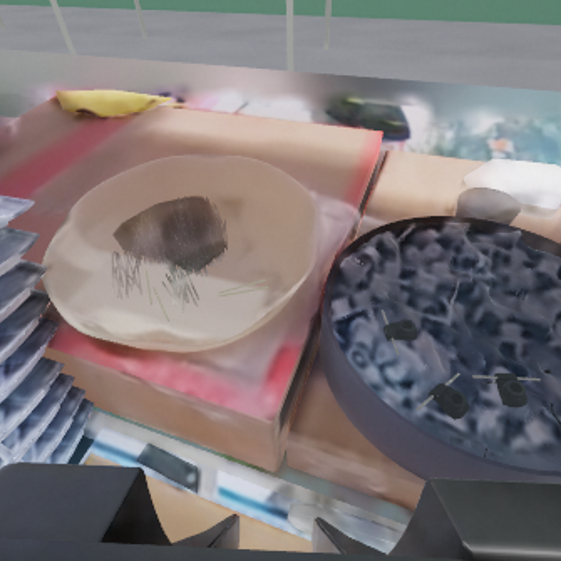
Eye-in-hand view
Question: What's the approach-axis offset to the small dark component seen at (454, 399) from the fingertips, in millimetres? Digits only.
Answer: 82

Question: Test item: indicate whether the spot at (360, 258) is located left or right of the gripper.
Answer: right

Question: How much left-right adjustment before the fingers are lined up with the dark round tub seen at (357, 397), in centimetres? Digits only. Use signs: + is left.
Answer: -4.8

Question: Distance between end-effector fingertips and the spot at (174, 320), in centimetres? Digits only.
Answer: 16.1

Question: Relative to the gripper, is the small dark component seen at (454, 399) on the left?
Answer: no

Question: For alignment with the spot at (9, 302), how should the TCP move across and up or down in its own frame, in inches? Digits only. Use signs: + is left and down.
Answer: (6.3, -2.1)

